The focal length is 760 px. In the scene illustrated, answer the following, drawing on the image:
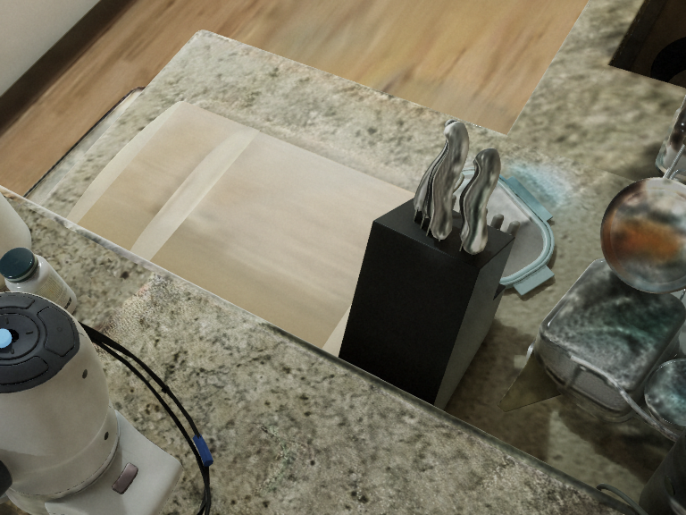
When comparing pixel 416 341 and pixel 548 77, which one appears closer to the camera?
pixel 416 341

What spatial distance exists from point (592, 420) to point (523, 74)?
5.438 feet

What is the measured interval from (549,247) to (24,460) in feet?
2.394

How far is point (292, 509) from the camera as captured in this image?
760mm

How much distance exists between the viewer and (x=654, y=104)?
1118mm

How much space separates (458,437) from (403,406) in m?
0.066

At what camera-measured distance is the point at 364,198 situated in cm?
106.3

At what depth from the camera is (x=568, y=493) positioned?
736 millimetres

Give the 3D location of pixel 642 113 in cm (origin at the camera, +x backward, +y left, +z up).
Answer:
(-111.1, -44.1, 21.1)

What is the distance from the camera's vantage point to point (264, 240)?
3.436 feet

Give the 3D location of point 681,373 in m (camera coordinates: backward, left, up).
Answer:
(-0.817, -0.366, -0.125)

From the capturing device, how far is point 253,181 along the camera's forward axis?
1.105 m

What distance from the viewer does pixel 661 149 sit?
106.5 cm

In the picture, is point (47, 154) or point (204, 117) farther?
point (47, 154)

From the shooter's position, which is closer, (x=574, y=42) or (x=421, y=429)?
(x=421, y=429)

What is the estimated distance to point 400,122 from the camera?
1.159 metres

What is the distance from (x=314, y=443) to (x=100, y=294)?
0.334m
